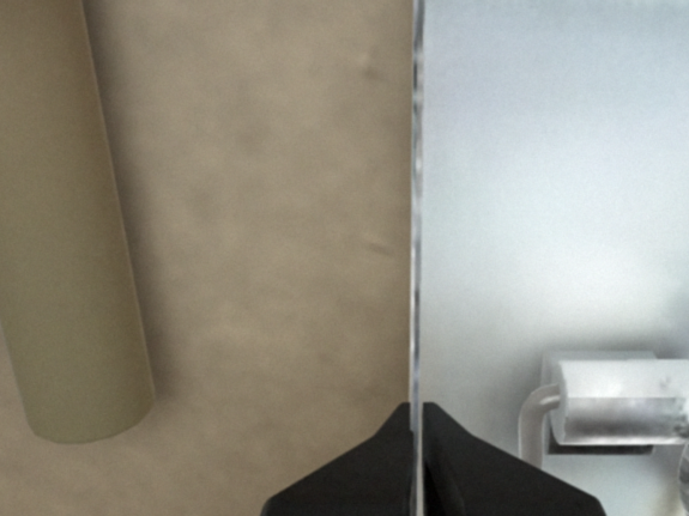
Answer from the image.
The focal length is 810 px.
Lateral offset, tool tip to the tan pole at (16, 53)? [cm]
left: 8.3 centimetres

Give the along-axis distance from the fingertip plane to the tan pole. [cm]
1.9 centimetres

Up-down offset from the TCP line to the tan pole, per the wrist camera? [cm]
up: 7.9 centimetres

